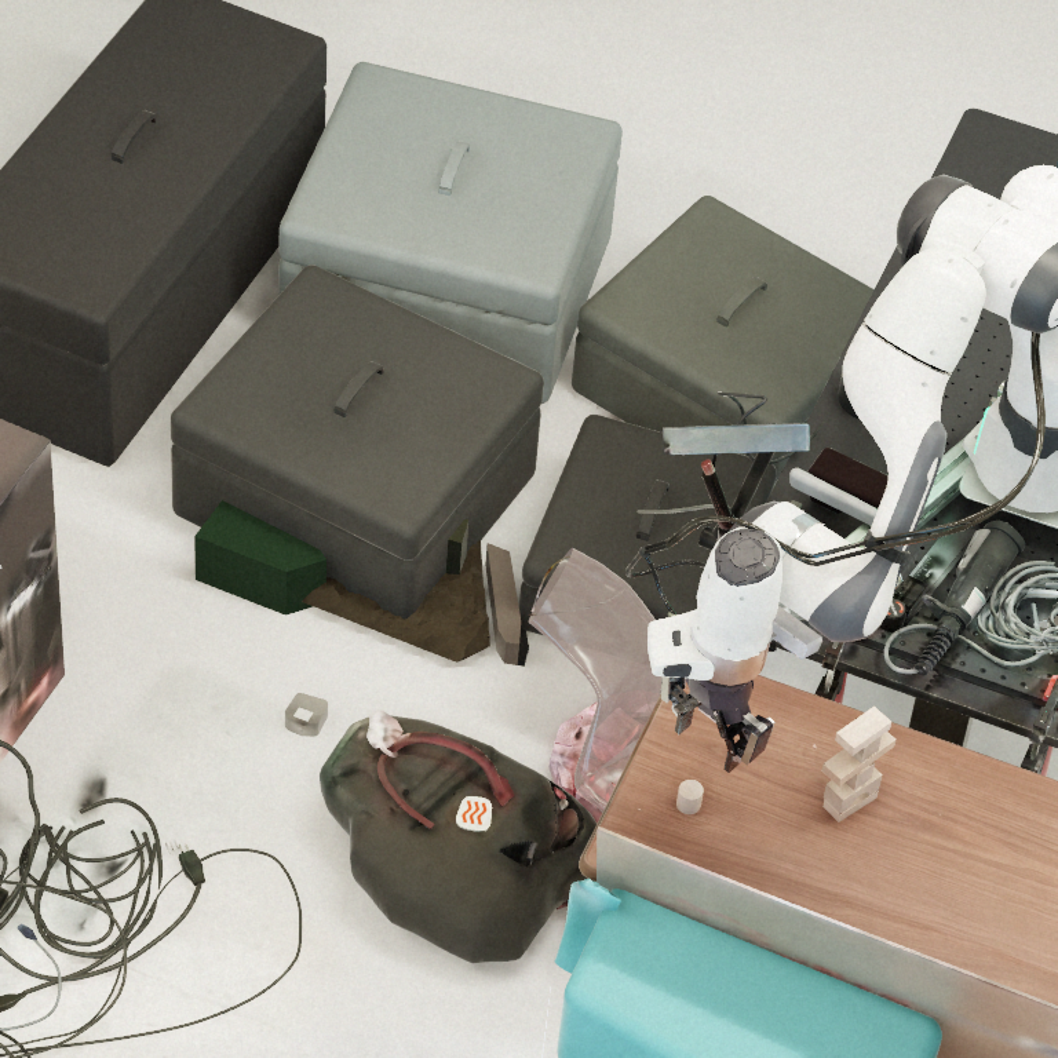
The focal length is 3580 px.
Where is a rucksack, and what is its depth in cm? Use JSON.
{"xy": [422, 828], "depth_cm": 480.3}
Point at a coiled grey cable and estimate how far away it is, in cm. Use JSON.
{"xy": [1025, 635], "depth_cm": 428.9}
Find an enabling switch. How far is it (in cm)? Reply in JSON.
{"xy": [977, 583], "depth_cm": 433.5}
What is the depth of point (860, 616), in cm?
382.2
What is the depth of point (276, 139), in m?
5.49
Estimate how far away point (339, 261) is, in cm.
538.3
